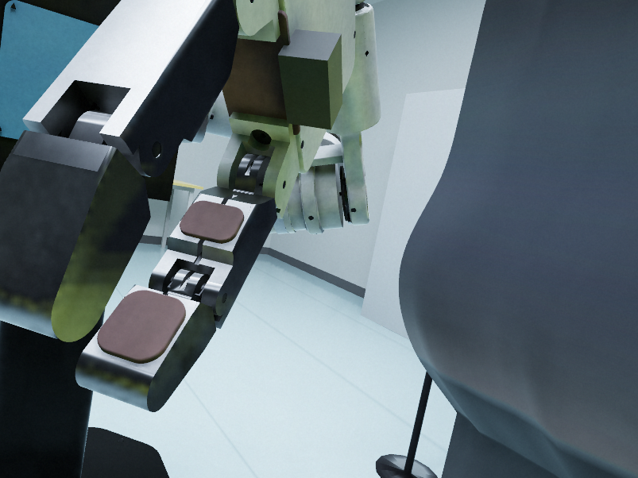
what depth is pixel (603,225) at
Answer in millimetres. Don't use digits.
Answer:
eight hundred fifty-nine millimetres
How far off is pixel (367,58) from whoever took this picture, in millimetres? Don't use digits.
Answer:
four hundred eighty-three millimetres
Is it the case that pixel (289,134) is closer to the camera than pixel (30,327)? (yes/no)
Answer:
no
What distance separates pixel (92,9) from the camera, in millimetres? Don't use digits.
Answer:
six hundred thirty millimetres
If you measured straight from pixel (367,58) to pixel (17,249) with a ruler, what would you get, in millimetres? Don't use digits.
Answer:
four hundred twenty-eight millimetres
